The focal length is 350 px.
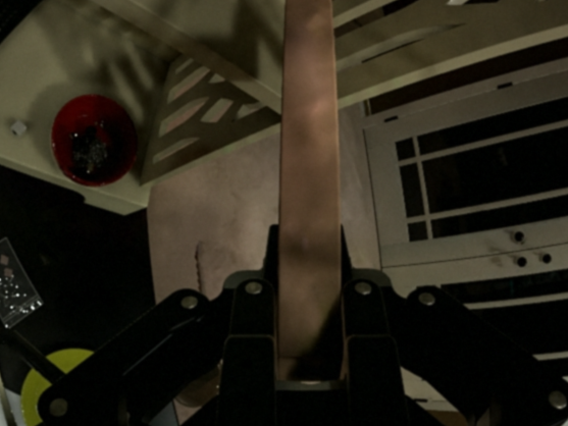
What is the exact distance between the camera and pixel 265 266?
0.11 meters

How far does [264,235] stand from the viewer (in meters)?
1.45

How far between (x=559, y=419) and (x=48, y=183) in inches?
23.50

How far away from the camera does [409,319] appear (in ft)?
0.30

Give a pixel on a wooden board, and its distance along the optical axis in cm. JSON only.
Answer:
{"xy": [317, 147], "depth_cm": 10.9}

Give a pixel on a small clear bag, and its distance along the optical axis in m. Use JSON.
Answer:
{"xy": [17, 295], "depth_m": 0.383}

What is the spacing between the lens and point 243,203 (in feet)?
4.54

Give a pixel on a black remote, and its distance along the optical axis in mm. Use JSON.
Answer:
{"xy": [10, 5], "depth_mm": 312}

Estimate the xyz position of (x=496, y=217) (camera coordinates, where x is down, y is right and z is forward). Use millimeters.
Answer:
(40, 1212, 1722)

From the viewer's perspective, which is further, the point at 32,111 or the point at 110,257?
the point at 110,257

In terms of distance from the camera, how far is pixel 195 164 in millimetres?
399

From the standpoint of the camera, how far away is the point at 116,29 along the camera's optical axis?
0.46m

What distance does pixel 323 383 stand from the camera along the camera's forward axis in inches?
2.90

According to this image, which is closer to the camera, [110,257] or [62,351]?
[62,351]

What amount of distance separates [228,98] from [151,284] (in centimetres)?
36.7

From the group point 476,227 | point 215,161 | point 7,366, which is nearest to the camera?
point 7,366

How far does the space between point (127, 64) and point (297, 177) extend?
1.683 feet

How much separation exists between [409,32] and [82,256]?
0.53 meters

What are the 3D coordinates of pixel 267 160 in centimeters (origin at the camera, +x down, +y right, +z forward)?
(-23.5, -7.4, 153.3)

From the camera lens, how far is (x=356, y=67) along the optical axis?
256 mm
